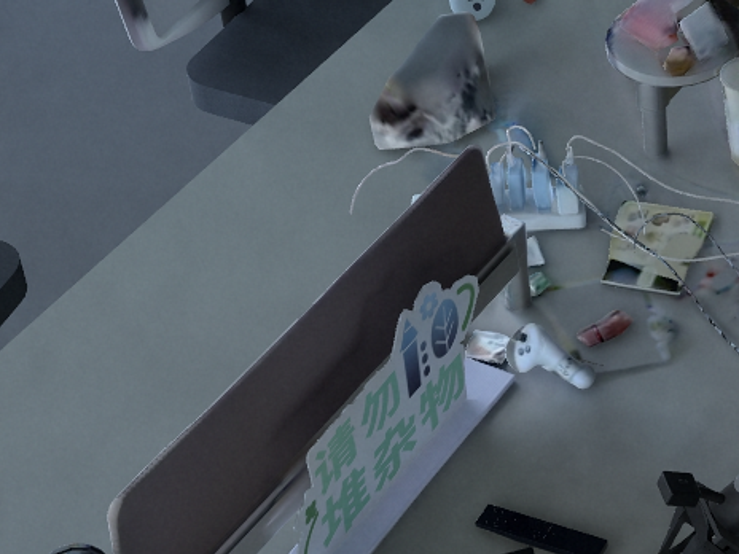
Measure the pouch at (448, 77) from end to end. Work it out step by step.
Actual size: about 17.5 cm
Edge pixels: (382, 90), (488, 70)
Size in the image = sqrt((488 - 382)^2 + (90 - 70)^2) = 108 px
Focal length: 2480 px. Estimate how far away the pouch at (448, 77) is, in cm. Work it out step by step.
Depth = focal length * actual size / size in the image = 2480 * 17.5 / 108 = 401.9 cm
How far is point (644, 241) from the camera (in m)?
3.576
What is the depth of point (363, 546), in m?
3.137
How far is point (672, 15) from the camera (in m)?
3.740
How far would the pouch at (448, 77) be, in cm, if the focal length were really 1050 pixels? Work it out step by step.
Depth = focal length * actual size / size in the image = 1050 * 17.5 / 108 = 170.1 cm
